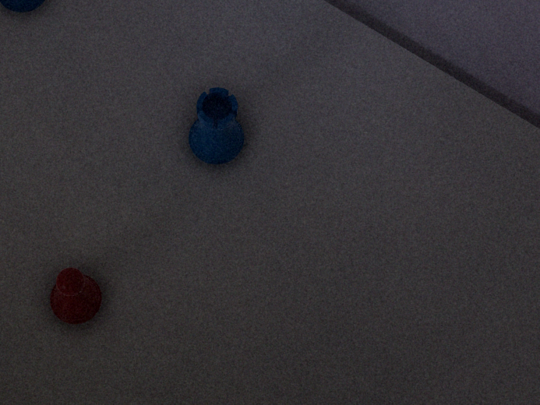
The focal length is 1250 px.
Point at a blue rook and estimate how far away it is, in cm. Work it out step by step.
Location: (225, 139)
Opposite edges: (191, 125), (240, 125)
Size in pixels = 240 − 191 = 49 px
Physical size ≈ 1.5 cm
Depth = focal length × physical size ÷ size in pixels = 1250 × 1.5 ÷ 49 = 38.3 cm
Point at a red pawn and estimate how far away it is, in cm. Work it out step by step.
Location: (68, 304)
Opposite edges: (67, 323), (84, 275)
Size in pixels = √((84 − 67)² + (323 − 275)²) = 51 px
Physical size ≈ 1.5 cm
Depth = focal length × physical size ÷ size in pixels = 1250 × 1.5 ÷ 51 = 36.8 cm
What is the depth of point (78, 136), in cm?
38.6
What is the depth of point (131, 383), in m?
0.35
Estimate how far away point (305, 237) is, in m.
0.37
